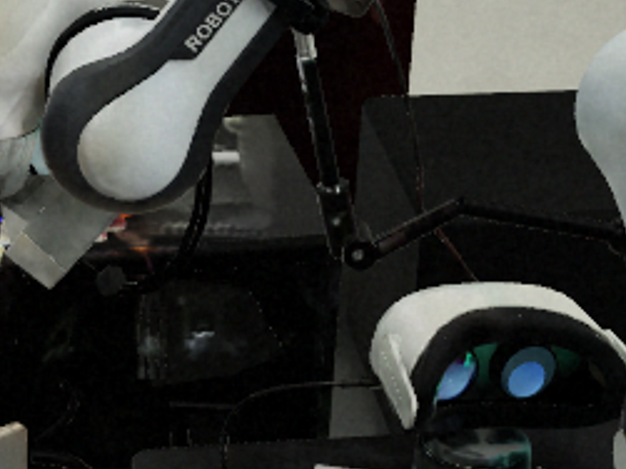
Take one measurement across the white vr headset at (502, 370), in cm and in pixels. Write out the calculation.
Actual span ≈ 11.0 cm
Edges: (500, 282), (504, 428)
Apparent span = √((504 − 500)² + (428 − 282)²) = 146 px
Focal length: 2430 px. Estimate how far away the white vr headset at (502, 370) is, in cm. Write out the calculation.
Distance = focal length × actual span ÷ apparent span = 2430 × 11.0 ÷ 146 = 183.1 cm
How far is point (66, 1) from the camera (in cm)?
147.0
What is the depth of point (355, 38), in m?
3.457
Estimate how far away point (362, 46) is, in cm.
346.3
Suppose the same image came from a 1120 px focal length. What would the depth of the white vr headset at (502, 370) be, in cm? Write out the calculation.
Distance = focal length × actual span ÷ apparent span = 1120 × 11.0 ÷ 146 = 84.4 cm
